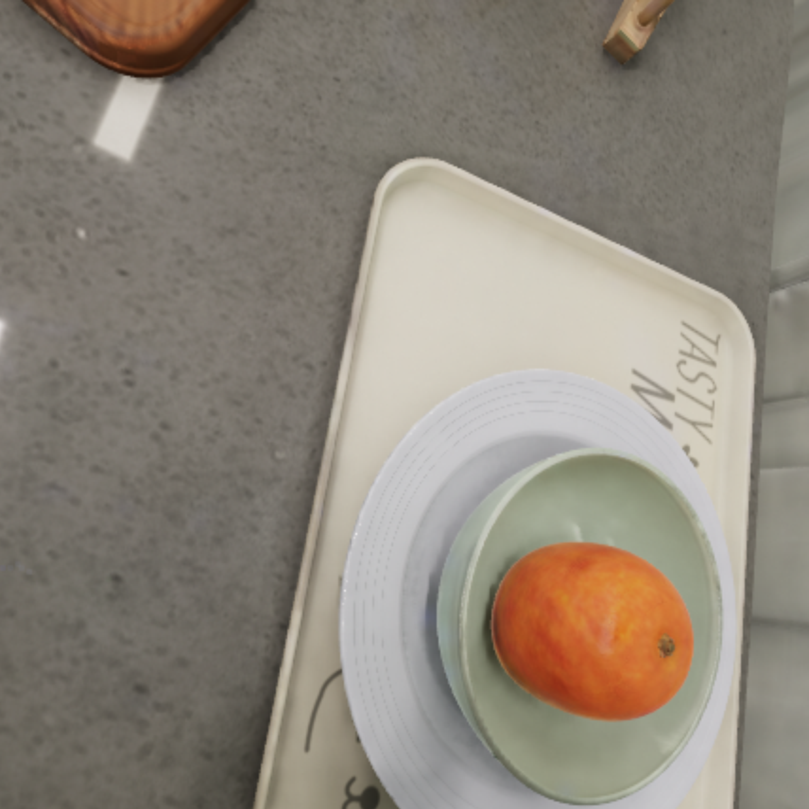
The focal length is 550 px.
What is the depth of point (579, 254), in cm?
32.4
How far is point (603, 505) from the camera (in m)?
0.27
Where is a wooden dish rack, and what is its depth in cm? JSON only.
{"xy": [637, 12], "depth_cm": 34.4}
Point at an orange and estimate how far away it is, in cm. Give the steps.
Position in the image: (590, 596)
Endpoints: (572, 714), (614, 546)
Size in pixels = sqrt((614 - 572)^2 + (714 - 546)^2) = 173 px
Actual size: about 6.9 cm
Distance = focal length * actual size / size in pixels = 550 * 6.9 / 173 = 21.9 cm
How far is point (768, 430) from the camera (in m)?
0.39
